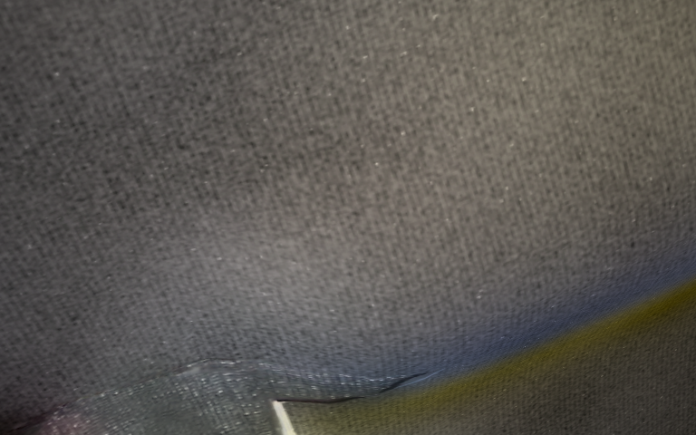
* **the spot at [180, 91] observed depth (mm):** 677
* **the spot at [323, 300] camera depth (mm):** 787
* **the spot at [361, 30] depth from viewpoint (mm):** 693
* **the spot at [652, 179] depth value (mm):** 788
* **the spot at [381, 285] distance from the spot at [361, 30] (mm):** 192
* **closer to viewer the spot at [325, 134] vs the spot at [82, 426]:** spot at [325, 134]
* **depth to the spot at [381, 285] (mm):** 775
